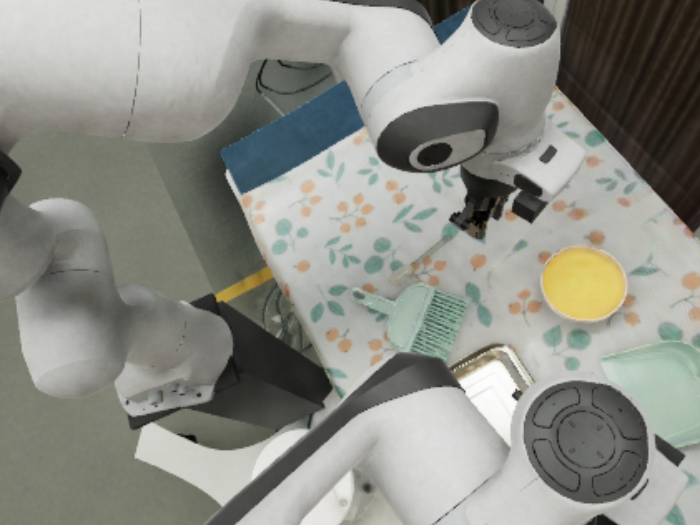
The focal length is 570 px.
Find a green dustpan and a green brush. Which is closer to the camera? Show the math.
Green dustpan: at (675, 402), depth ≈ 78.7 cm
Green brush: at (401, 311), depth ≈ 92.5 cm
Comparison: 78.7 < 92.5
Answer: green dustpan
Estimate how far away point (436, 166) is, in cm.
52.3
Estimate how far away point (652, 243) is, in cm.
87.4
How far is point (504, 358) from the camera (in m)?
0.86
